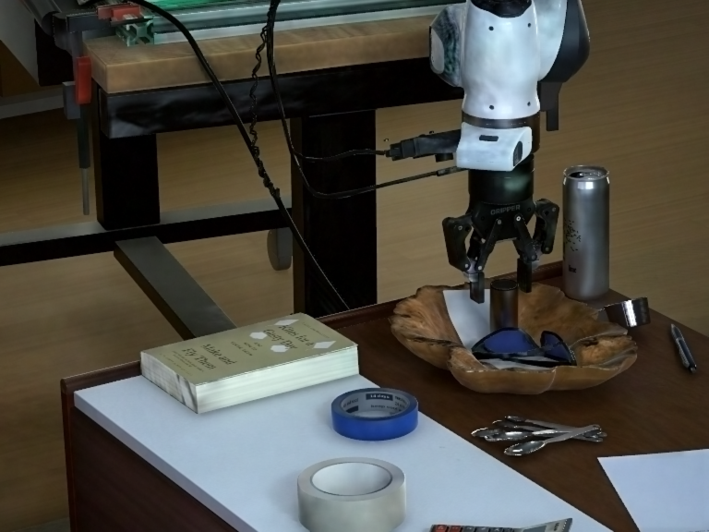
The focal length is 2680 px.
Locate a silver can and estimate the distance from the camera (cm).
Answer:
(581,227), 322.3 cm

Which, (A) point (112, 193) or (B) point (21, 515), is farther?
(A) point (112, 193)

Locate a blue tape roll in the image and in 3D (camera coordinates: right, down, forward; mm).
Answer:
(372, 397), at (20, 145, 2947)

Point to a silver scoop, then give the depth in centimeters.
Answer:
(627, 320), 312.1 centimeters

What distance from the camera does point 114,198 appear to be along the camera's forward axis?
173.62 inches

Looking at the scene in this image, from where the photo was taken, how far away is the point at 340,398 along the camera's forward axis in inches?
115.29

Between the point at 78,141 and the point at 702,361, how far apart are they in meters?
0.821

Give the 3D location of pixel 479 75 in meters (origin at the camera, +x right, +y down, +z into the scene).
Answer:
(0.138, -0.210, 2.948)

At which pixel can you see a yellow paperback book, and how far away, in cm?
[277, 350], 303.9 cm

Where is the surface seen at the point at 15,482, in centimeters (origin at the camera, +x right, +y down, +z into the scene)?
(-48.2, 30.8, 380.6)

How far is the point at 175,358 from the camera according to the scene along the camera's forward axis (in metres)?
3.023

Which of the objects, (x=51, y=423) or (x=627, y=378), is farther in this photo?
(x=51, y=423)

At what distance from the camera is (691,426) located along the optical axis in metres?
2.892

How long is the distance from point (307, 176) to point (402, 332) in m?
0.362

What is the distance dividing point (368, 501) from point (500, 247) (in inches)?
81.62

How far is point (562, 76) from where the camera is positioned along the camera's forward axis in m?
3.061

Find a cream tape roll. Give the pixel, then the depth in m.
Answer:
(374, 509), 2.644 m

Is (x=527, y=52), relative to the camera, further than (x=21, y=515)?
No

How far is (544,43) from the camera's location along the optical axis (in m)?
3.030

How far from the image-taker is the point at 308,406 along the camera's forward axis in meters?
2.972

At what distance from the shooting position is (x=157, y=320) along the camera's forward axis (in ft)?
14.414

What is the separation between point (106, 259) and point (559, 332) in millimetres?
1717

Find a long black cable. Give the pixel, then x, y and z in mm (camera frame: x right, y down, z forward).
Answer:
[179, 25], at (-210, -289, 3215)
